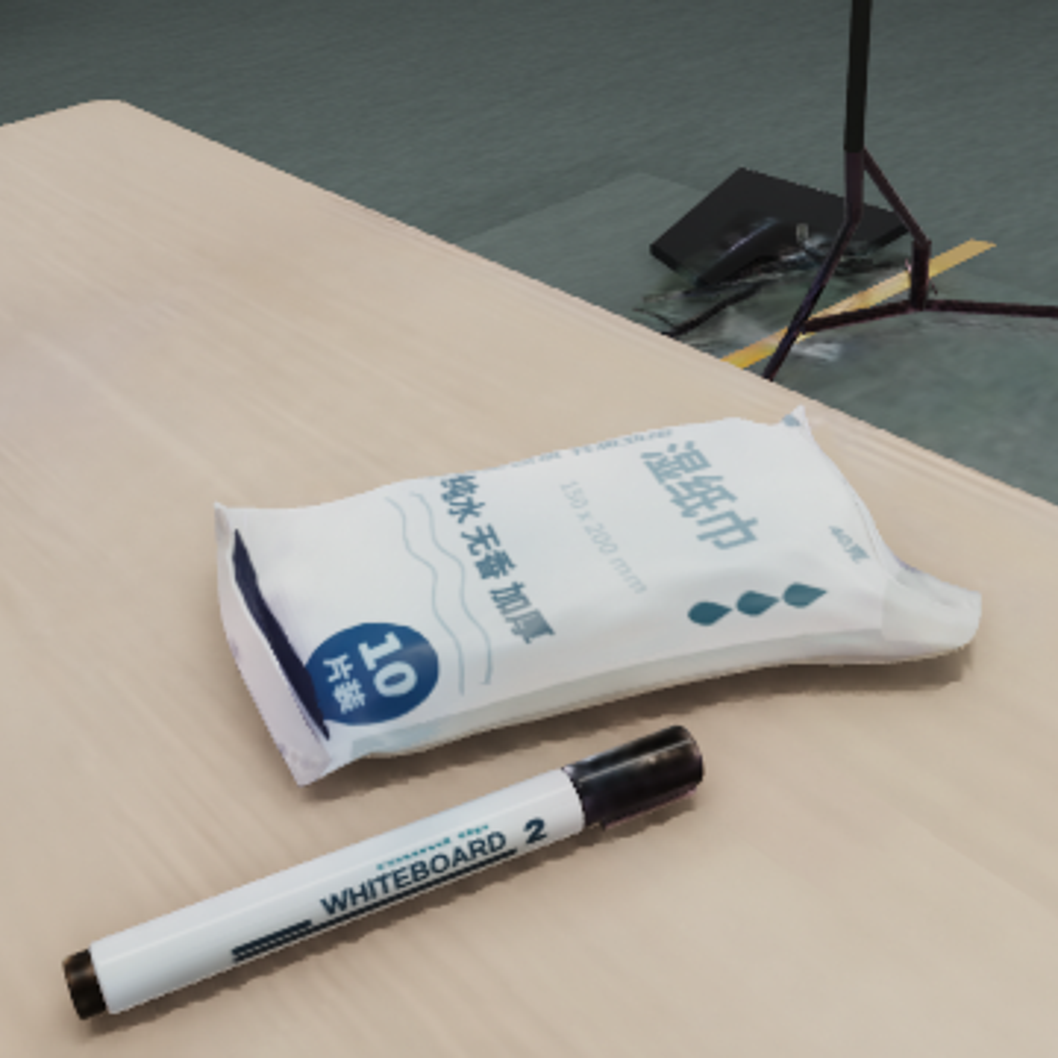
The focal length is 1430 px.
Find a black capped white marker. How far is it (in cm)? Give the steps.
Position in the image: (483, 844)
Endpoints: (70, 990), (575, 796)
Span in pixels = √((575 − 70)² + (990 − 796)²) = 541 px
Real span ≈ 11.1 cm
Distance from the camera = focal length × real span / span in pixels = 1430 × 11.1 / 541 = 29.3 cm
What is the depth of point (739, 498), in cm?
37.6
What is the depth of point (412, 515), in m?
0.377
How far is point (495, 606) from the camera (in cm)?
35.1
